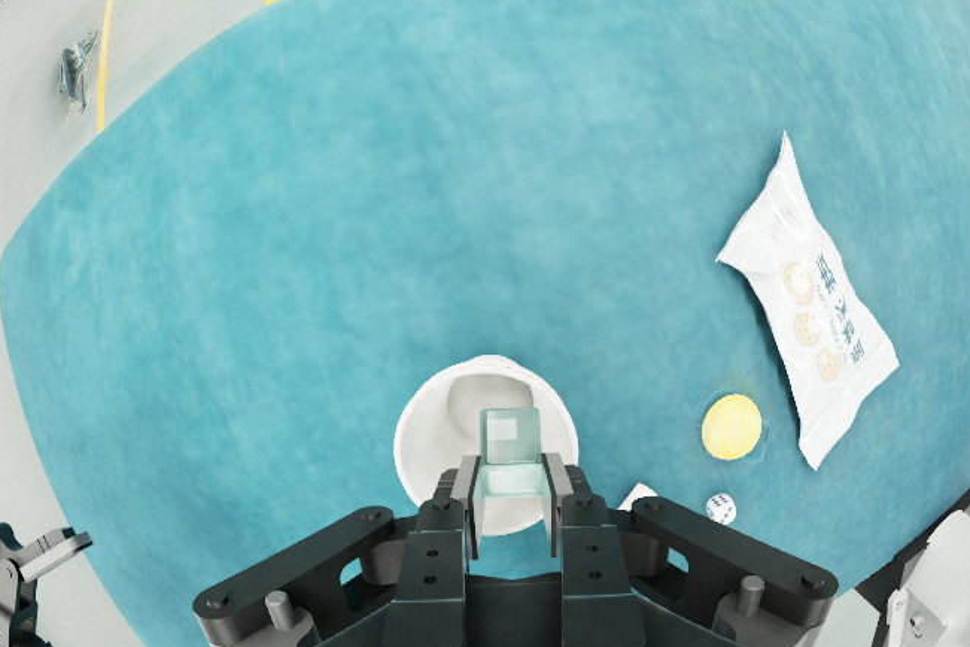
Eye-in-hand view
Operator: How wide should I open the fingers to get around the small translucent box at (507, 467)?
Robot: about 0.022 m
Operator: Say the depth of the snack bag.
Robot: about 0.248 m
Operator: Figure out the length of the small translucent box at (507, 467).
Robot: about 0.032 m
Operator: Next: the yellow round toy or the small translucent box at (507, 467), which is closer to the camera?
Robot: the small translucent box
